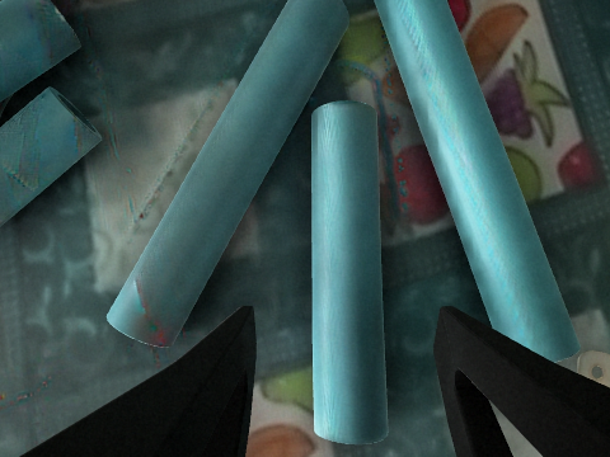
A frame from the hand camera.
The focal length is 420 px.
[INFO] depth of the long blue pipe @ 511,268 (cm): 12
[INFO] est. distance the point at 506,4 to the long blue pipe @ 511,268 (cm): 10
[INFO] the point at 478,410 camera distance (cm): 8
